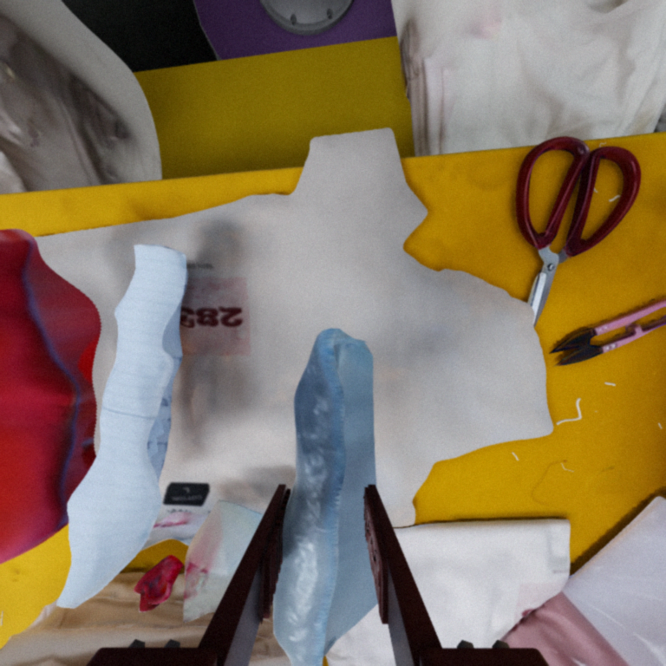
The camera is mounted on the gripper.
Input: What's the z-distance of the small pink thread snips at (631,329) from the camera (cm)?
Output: 20.0cm
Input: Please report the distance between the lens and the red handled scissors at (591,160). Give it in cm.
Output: 17.9cm
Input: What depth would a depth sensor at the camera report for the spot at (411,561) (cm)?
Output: 22.6cm
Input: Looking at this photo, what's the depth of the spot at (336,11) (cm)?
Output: 54.1cm
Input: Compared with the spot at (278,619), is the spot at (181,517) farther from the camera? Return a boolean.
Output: true
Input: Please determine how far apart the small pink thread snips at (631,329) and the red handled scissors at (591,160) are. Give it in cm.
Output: 14.6cm
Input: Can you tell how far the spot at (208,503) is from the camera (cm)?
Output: 22.6cm
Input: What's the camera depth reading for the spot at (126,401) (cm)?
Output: 14.1cm
